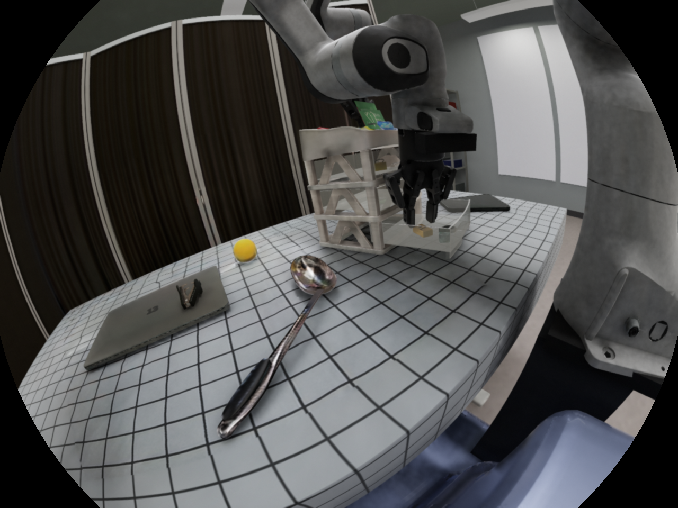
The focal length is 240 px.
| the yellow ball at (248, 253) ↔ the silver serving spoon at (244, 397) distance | 13.8 inches |
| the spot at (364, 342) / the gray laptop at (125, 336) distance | 14.7 inches |
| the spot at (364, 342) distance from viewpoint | 9.3 inches |
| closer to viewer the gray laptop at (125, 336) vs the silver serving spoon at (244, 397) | the silver serving spoon |
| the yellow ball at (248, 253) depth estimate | 18.8 inches |
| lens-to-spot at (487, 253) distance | 13.7 inches |
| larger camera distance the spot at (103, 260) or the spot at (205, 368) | the spot at (103, 260) |
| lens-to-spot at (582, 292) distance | 5.5 inches |
